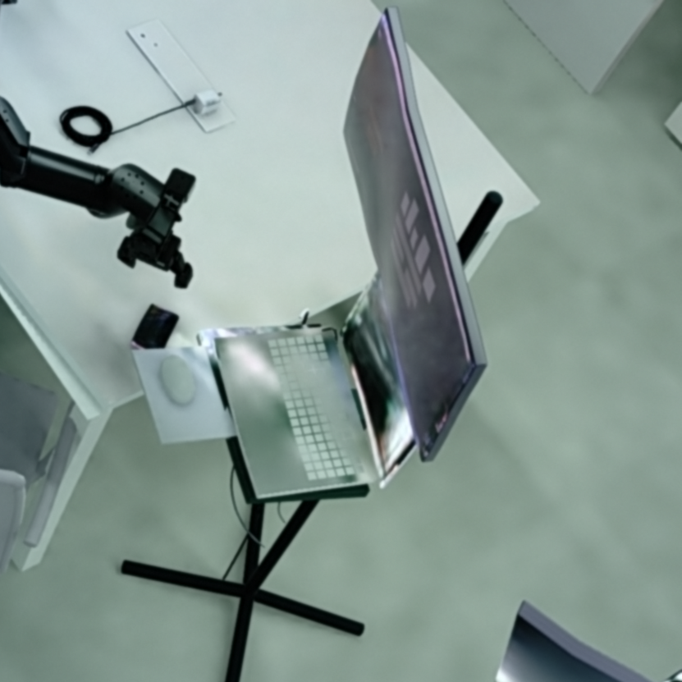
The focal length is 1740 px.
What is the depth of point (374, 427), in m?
3.078
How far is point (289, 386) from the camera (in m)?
3.090
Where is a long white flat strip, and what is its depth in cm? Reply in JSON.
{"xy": [175, 68], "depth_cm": 363.7}
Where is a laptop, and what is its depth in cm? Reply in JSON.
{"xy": [323, 424], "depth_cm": 306.8}
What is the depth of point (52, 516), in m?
3.577
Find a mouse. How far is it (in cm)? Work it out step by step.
Location: (181, 373)
Edge pixels: (162, 385), (192, 373)
Span in the image = √((192 − 162)² + (385 − 373)²) = 32 px
True span ≈ 5.6 cm
Distance from the camera = focal length × true span ÷ span in the image = 1740 × 5.6 ÷ 32 = 304.5 cm
